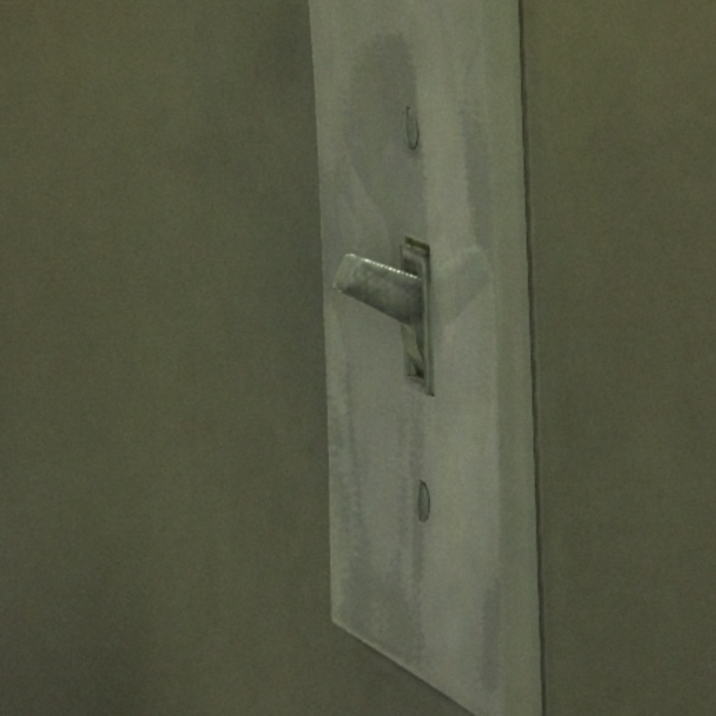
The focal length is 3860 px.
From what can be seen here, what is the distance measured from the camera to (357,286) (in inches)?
24.07

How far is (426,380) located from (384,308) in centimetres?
1.4

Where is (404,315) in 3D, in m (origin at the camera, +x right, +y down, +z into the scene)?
(0.007, -0.007, 0.615)

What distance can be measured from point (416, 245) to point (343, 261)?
13 mm

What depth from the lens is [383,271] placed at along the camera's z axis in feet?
2.010

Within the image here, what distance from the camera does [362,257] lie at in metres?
0.616

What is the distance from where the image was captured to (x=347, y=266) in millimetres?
613

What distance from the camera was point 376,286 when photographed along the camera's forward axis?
613 millimetres

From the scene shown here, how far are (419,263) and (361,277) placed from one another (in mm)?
10

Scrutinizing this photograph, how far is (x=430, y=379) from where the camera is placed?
0.617 meters

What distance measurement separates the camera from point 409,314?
615 mm

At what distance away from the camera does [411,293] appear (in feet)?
2.018

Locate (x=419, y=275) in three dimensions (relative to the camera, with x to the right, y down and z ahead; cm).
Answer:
(1.0, -1.3, 62.0)
